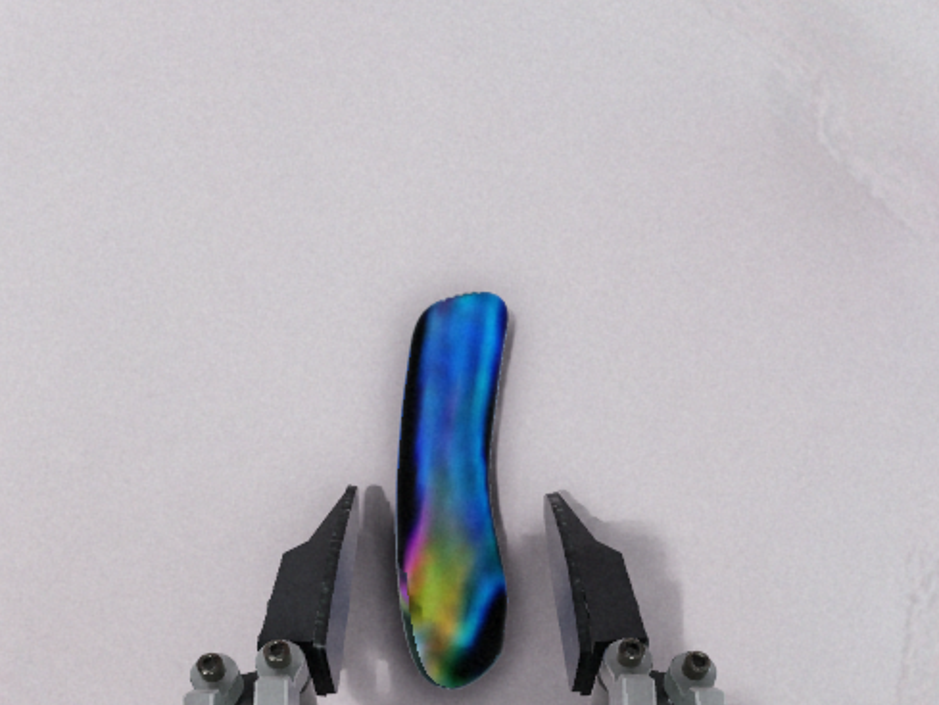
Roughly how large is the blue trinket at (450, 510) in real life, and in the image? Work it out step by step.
Real size ≈ 11.3 cm
Edges: (450, 689), (452, 295)
Apparent size = sqrt((452 - 450)^2 + (689 - 295)^2) = 394 px
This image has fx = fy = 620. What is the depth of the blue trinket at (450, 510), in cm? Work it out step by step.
Depth = focal length * real size / apparent size = 620 * 11.3 / 394 = 17.8 cm
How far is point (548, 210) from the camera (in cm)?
19.1
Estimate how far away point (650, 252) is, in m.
0.19
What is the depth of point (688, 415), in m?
0.19
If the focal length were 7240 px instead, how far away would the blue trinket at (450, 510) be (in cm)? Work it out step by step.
Depth = focal length * real size / apparent size = 7240 * 11.3 / 394 = 207.6 cm
